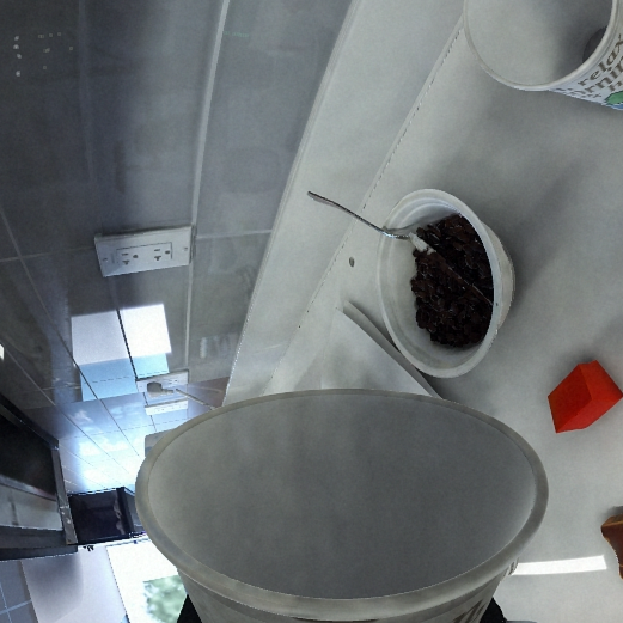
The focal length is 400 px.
In this photo, of the spot at pixel x=331, y=223 and the white bowl at x=397, y=283, the one closer to the camera is the white bowl at x=397, y=283.
The segment joining the red block at x=574, y=397 and the white bowl at x=397, y=283 has a length of 20.2 cm.
From the camera's viewpoint, the farther of the red block at x=574, y=397 and the cup at x=376, y=572 is the red block.
The spot at pixel x=604, y=511 lies at roughly 22.3 cm from the camera.
